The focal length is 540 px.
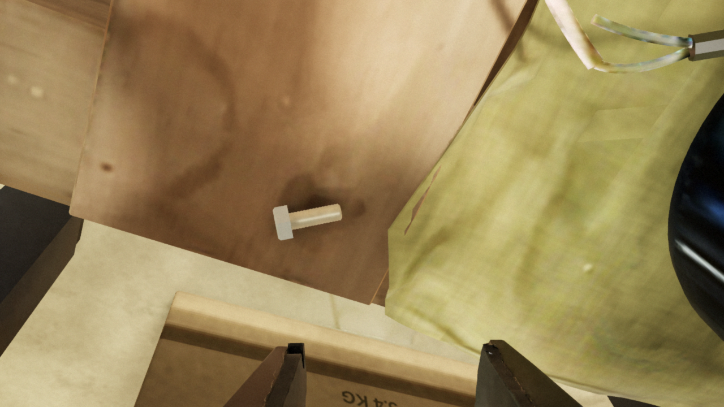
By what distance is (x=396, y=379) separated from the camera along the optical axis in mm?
531

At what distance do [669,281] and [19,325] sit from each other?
1.305ft

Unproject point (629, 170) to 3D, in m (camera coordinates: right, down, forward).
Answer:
(0.080, -0.010, 0.160)

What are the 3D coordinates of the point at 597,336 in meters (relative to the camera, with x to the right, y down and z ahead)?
(0.083, 0.047, 0.190)

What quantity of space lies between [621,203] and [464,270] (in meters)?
0.053

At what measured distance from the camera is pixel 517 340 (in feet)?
0.617

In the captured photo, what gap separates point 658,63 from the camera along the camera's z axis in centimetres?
11.4

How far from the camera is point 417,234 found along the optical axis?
0.553ft

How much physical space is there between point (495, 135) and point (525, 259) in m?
0.043

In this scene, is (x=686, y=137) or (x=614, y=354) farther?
(x=614, y=354)

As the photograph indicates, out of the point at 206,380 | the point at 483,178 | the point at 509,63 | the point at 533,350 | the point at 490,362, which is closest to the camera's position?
the point at 490,362

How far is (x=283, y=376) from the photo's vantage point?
0.084 meters

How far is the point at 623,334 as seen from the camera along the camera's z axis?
0.626 feet

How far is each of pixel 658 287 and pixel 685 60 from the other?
0.077 meters

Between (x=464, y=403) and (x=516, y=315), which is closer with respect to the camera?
(x=516, y=315)

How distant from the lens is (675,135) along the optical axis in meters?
0.155

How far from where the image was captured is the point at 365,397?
49.6 cm

